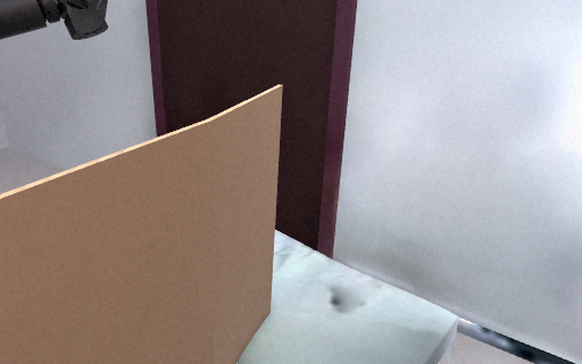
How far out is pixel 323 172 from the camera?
1.63m

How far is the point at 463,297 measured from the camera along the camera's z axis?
1496 mm

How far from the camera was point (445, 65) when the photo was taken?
4.247 feet

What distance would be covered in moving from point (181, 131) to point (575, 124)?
1134mm

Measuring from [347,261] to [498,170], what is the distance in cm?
66.7

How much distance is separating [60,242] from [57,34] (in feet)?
7.81

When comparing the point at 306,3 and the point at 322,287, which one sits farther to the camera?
the point at 306,3

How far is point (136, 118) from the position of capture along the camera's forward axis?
215.9 centimetres

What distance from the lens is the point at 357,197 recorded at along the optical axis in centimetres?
160.3

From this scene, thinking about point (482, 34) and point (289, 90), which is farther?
point (289, 90)

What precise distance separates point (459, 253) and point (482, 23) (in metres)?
0.71

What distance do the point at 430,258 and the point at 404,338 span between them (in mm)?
799

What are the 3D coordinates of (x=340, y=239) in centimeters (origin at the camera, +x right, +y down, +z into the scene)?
(19.1, 22.1, 170.5)

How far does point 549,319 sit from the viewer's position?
1359 mm

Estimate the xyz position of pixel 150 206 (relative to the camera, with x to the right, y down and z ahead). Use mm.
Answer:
(-128, 22, 403)

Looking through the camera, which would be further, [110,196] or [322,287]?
[322,287]

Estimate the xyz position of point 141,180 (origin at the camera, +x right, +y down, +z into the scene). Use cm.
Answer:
(-13.0, -0.1, 38.5)

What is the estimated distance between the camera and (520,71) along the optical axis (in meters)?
1.19

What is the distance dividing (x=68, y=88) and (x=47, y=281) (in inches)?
94.04

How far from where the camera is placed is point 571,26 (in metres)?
1.10

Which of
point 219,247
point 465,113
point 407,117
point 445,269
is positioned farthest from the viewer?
point 445,269

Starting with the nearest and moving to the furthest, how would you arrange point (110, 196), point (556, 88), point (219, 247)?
point (110, 196) < point (219, 247) < point (556, 88)

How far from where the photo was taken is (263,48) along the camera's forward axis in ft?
5.28
